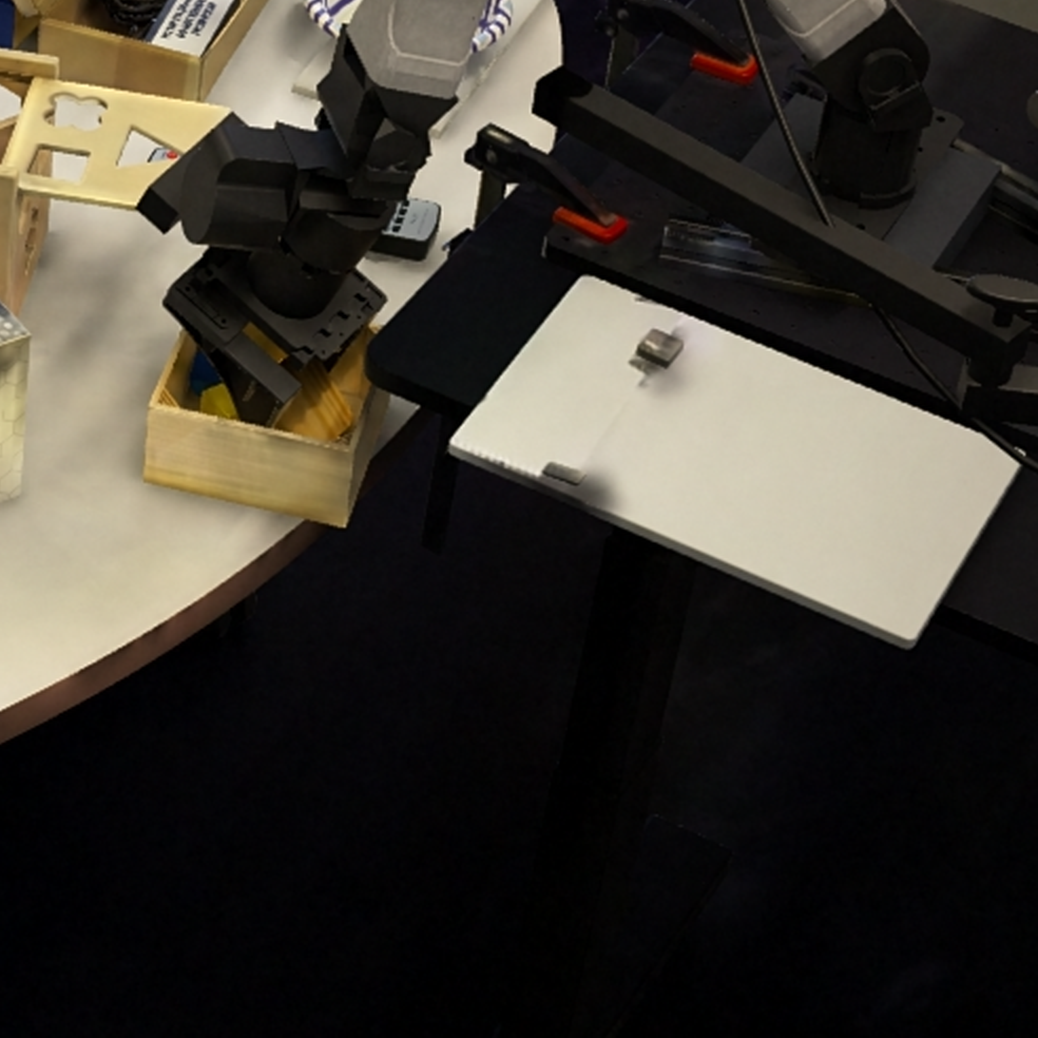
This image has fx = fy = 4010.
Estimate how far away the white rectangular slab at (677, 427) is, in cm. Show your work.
True size ≈ 29.2 cm
Edge pixels: (515, 358), (970, 553)
Size in pixels = √((970 − 515)² + (553 − 358)²) = 495 px
Distance from the camera = focal length × true size / size in pixels = 4010 × 29.2 / 495 = 236.5 cm
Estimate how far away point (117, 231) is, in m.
2.73
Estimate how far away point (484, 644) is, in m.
3.54
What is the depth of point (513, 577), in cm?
361.5
